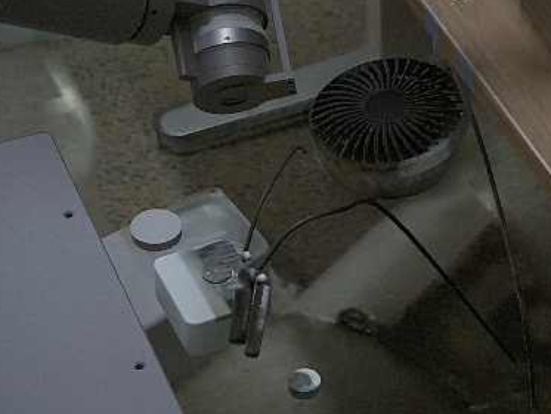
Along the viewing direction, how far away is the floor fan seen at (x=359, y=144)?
11.0 ft.

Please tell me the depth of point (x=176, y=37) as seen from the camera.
6.8 ft.

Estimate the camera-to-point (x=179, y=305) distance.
8.8 ft.

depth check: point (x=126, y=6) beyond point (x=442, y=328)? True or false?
False.

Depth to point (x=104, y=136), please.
11.4 ft.

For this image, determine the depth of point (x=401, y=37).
11.4 ft.

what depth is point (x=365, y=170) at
10.8 ft.

